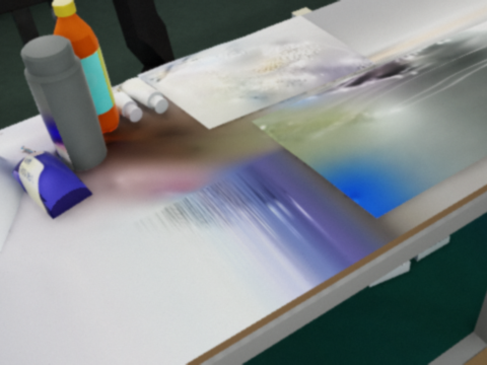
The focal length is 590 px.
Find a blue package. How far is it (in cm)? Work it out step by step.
Position in the image: (37, 169)
Opposite edges: (33, 200), (67, 166)
Size in pixels = √((67 − 33)² + (200 − 166)²) = 48 px
Real size ≈ 7.1 cm
Distance = focal length × real size / size in pixels = 590 × 7.1 / 48 = 87.3 cm
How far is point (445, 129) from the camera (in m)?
0.92
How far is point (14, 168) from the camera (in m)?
0.91
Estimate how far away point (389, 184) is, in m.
0.86
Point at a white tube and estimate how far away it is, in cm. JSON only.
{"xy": [154, 103], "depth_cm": 101.7}
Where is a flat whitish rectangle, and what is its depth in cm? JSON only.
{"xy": [215, 74], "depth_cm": 106.6}
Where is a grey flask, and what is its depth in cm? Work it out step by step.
Position in the image: (70, 100)
Opposite edges: (40, 36), (91, 168)
Size in pixels = √((91 − 40)² + (168 − 36)²) = 142 px
Real size ≈ 21.0 cm
Distance = focal length × real size / size in pixels = 590 × 21.0 / 142 = 87.3 cm
